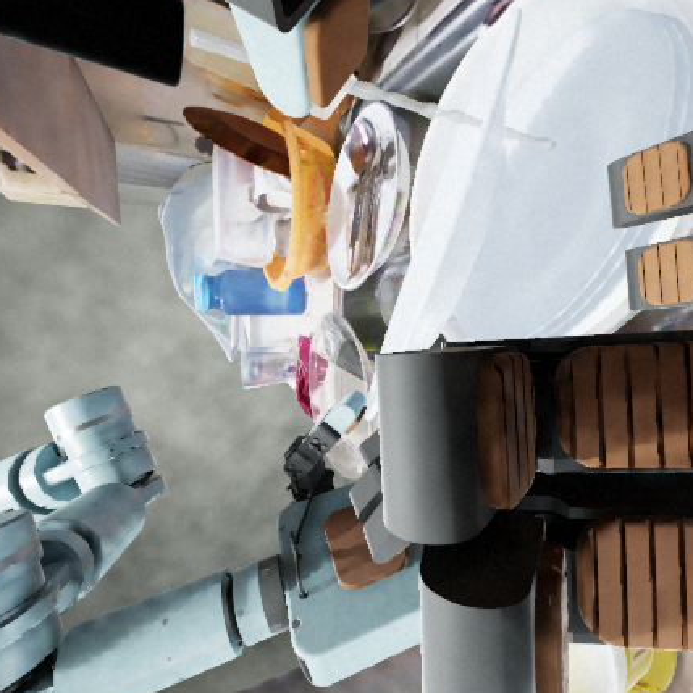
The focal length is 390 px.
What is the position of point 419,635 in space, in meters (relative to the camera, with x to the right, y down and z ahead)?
(0.043, 0.163, 0.215)

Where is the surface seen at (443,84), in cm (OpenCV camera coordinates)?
(11.8, -30.7, 44.7)

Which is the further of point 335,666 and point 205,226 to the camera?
point 205,226

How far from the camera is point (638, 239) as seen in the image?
0.203 meters

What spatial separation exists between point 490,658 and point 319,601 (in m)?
0.224

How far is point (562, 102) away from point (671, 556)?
35.7 cm

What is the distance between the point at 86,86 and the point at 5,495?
26.83 inches

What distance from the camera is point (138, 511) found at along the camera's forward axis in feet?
1.256

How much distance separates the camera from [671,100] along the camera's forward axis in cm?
18.7

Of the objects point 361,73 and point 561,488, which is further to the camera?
point 361,73

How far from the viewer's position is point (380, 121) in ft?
1.597

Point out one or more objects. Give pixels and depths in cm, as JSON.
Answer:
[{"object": "white plate", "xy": [425, 293], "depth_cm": 14.6}]

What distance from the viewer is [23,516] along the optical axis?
0.234 metres

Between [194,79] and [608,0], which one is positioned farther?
[194,79]

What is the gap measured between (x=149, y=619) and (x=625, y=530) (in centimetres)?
26.3

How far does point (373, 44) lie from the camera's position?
1.731ft

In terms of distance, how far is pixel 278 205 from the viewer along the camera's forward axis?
66.8 centimetres

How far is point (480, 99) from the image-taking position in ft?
0.828
